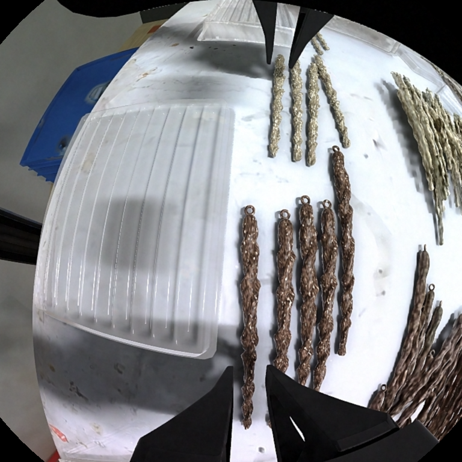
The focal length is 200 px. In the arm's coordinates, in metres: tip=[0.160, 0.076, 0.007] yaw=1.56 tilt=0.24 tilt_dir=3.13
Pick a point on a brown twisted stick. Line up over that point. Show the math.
Brown twisted stick: at (310, 306)
Spot straight below the gripper: (247, 364)
Error right in the image ~ 0.038 m
Error up in the image ~ 0.036 m
Image right, in the arm's axes = (cos(yaw), sin(yaw)) = (cos(1.56), sin(1.56)) = (0.011, 1.000)
Image up, in the arm's axes = (-sin(yaw), cos(yaw)) = (-1.000, 0.011)
Move = error right * image right + error up * image up = 0.038 * (0.011, 1.000) + 0.036 * (-1.000, 0.011) = (-0.036, 0.038) m
New position = tip + move = (0.160, 0.076) + (-0.036, 0.038) = (0.124, 0.114) m
Distance to move = sqrt((-0.036)**2 + 0.038**2) = 0.052 m
Lined up before the move (within 0.02 m)? 0.052 >= 0.02, so no
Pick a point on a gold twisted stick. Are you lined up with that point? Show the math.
Gold twisted stick: at (313, 130)
Spot straight below the gripper: (247, 364)
Error right in the image ~ 0.056 m
Error up in the image ~ 0.167 m
Image right, in the arm's axes = (cos(yaw), sin(yaw)) = (cos(1.56), sin(1.56)) = (0.011, 1.000)
Image up, in the arm's axes = (-sin(yaw), cos(yaw)) = (-1.000, 0.011)
Move = error right * image right + error up * image up = 0.056 * (0.011, 1.000) + 0.167 * (-1.000, 0.011) = (-0.166, 0.058) m
New position = tip + move = (0.160, 0.076) + (-0.166, 0.058) = (-0.006, 0.134) m
Distance to move = sqrt((-0.166)**2 + 0.058**2) = 0.176 m
Lined up (within 0.02 m)? 0.176 >= 0.02, so no
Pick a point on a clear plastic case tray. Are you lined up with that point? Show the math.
Clear plastic case tray: at (104, 215)
Spot straight below the gripper: (247, 364)
Error right in the image ~ -0.100 m
Error up in the image ~ 0.094 m
Image right, in the arm's axes = (cos(yaw), sin(yaw)) = (cos(1.56), sin(1.56)) = (0.011, 1.000)
Image up, in the arm's axes = (-sin(yaw), cos(yaw)) = (-1.000, 0.011)
Move = error right * image right + error up * image up = -0.100 * (0.011, 1.000) + 0.094 * (-1.000, 0.011) = (-0.095, -0.099) m
New position = tip + move = (0.160, 0.076) + (-0.095, -0.099) = (0.065, -0.023) m
Distance to move = sqrt((-0.095)**2 + (-0.099)**2) = 0.137 m
Lined up (within 0.02 m)? 0.137 >= 0.02, so no
